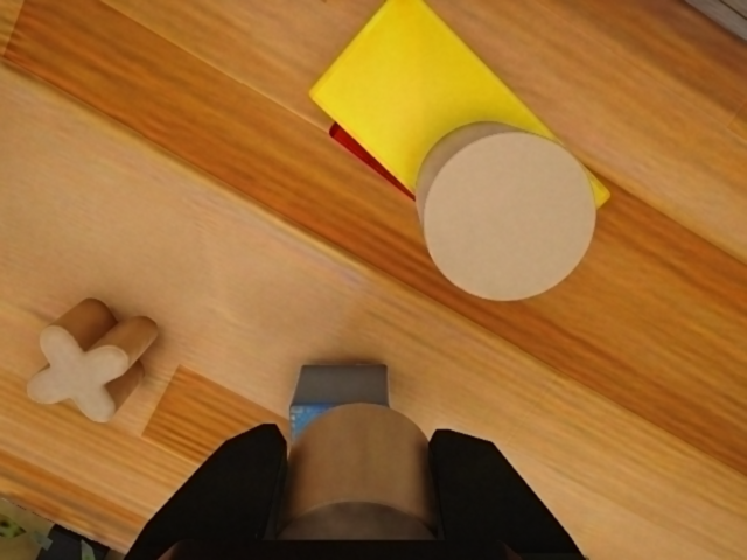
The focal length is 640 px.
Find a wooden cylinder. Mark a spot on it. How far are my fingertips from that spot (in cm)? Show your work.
Where the fingertips would meet: pixel (360, 479), depth ≈ 12.0 cm
Wooden cylinder: pixel (508, 230), depth ≈ 10.5 cm
Forward = object depth - fingertip depth = 10.5 - 12.0 = -1.5 cm
Right of the fingertips ≈ 2.5 cm
Down from the fingertips ≈ -4.6 cm
Total distance = √(forward² + right² + down²) = √((-1.5)² + 2.5² + (-4.6)²) = 5.4 cm
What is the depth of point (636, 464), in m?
0.218
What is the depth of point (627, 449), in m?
0.216
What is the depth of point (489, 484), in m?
0.099
